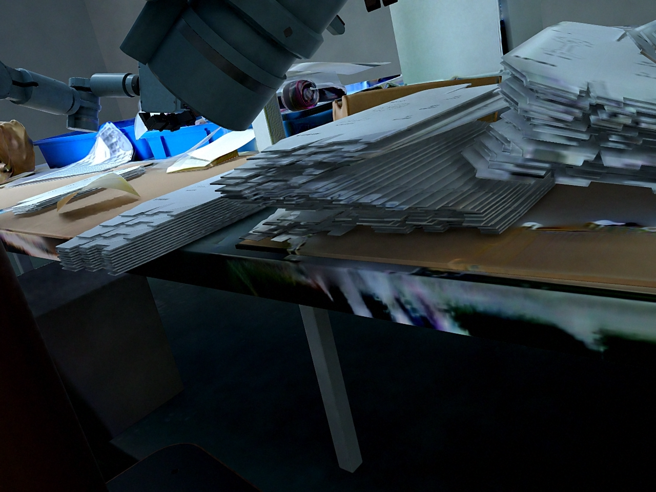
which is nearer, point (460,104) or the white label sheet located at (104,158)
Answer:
point (460,104)
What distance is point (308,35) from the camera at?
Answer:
about 0.294 metres
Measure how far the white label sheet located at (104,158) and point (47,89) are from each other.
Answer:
about 0.449 metres
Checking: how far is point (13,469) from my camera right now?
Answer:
about 0.515 metres
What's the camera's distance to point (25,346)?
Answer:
about 0.531 metres
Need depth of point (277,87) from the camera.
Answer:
about 0.321 metres
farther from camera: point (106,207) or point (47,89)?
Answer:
point (47,89)
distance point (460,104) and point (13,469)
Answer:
about 0.525 metres
